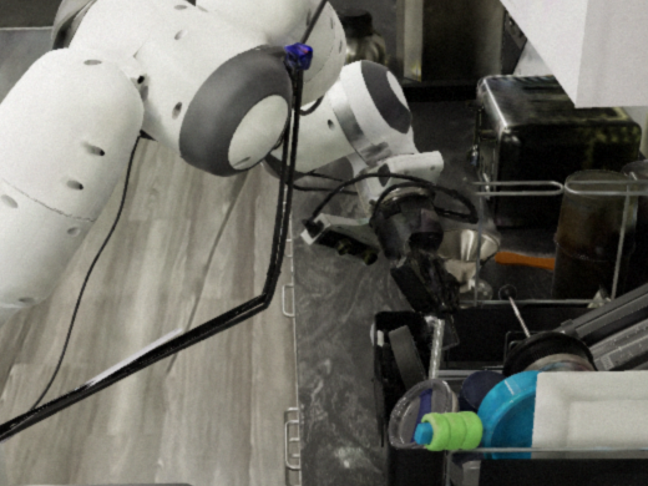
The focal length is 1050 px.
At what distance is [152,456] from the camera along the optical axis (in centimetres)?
263.0

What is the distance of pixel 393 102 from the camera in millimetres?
1186

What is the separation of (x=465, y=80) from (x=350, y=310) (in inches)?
37.58

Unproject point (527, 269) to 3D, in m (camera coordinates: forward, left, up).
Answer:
(1.709, -0.327, -0.043)

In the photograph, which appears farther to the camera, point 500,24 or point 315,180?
point 500,24

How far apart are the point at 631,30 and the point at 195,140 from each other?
1.586ft

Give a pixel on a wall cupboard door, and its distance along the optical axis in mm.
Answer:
[552,1], 1164 mm

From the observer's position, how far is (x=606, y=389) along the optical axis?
105.1 centimetres

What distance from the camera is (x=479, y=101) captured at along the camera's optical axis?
193.4cm

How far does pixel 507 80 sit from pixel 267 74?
1.196 meters

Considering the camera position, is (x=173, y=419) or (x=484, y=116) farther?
(x=173, y=419)

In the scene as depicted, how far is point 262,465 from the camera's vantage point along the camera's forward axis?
260.4 centimetres

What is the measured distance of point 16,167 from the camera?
2.470 feet

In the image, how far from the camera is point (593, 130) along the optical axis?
1743mm

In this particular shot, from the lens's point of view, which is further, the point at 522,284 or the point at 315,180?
the point at 315,180

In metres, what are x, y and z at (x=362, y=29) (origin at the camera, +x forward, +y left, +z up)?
(2.352, -0.084, 0.477)

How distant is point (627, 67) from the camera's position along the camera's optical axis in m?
1.065

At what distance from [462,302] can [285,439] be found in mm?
385
